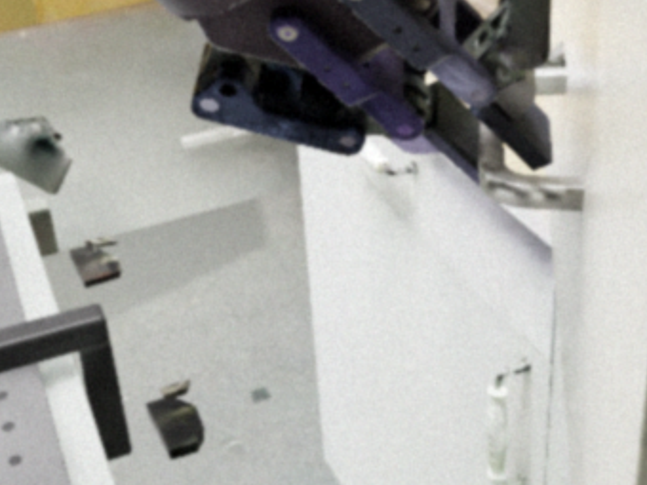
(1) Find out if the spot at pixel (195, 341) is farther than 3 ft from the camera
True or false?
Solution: true
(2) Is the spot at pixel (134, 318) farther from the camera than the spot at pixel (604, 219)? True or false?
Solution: true
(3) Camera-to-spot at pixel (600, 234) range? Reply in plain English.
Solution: The spot at pixel (600, 234) sits 0.9 ft from the camera.
